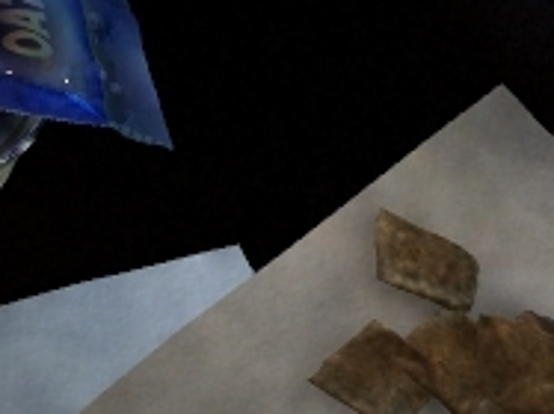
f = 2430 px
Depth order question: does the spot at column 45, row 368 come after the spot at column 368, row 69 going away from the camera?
no
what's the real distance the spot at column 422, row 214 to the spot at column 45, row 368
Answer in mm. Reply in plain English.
The actual distance between the spot at column 422, row 214 and the spot at column 45, row 368 is close to 108mm.
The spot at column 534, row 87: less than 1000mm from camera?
yes
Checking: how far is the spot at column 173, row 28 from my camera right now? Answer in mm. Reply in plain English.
In this image, the depth of the spot at column 173, row 28 is roughly 568mm.
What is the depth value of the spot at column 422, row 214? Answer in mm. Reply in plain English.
By my estimate, the spot at column 422, row 214 is 559mm from the camera.
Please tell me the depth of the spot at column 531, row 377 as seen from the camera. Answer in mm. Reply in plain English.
The camera depth at the spot at column 531, row 377 is 534mm.
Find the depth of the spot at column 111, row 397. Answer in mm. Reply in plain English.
Along the camera's viewing axis, the spot at column 111, row 397 is 494mm out.
